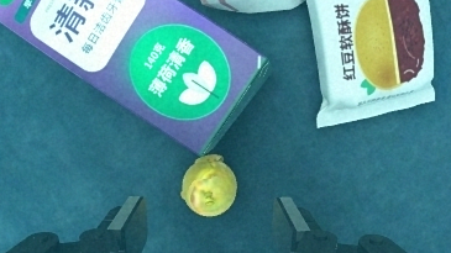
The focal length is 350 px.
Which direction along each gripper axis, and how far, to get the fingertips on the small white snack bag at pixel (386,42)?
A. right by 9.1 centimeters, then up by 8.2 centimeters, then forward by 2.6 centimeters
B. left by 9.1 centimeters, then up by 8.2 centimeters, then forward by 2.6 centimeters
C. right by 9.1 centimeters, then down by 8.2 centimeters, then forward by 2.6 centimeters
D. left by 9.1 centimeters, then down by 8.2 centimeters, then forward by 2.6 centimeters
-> A. right by 9.1 centimeters, then up by 8.2 centimeters, then forward by 2.6 centimeters
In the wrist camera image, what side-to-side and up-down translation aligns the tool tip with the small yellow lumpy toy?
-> right by 0.1 centimeters, then up by 0.5 centimeters
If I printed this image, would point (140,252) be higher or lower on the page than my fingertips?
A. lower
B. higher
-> A. lower
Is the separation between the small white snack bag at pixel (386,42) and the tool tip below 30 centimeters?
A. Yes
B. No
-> A. Yes
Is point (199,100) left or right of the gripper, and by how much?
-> left by 0.5 centimeters
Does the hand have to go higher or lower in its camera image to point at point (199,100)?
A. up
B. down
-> A. up
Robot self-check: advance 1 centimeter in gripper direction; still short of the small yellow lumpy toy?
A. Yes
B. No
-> A. Yes
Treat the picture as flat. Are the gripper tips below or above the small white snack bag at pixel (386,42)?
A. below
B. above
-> A. below
